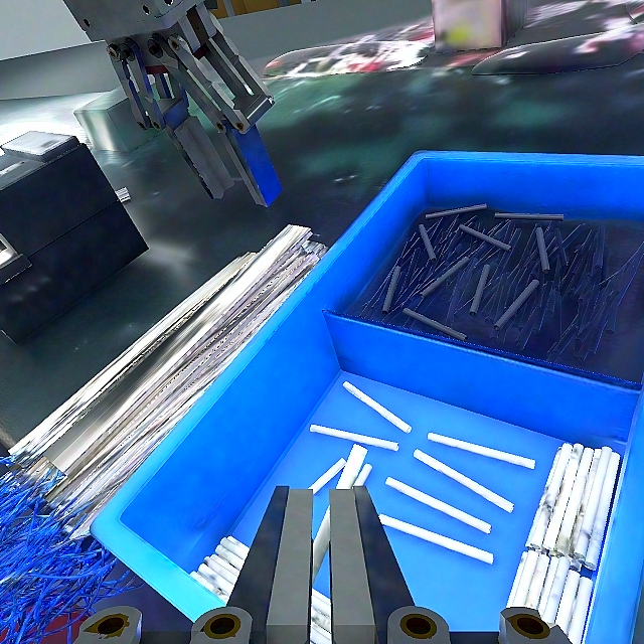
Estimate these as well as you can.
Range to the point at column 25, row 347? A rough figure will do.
Looks like 51 centimeters.
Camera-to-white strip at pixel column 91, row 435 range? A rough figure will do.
That's 30 centimeters.
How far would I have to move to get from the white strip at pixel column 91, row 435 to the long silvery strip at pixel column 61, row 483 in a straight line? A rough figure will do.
Roughly 3 centimeters.
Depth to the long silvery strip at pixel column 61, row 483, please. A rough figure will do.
The long silvery strip at pixel column 61, row 483 sits about 29 centimeters away.
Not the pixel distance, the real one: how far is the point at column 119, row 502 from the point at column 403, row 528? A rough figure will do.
Close to 15 centimeters.
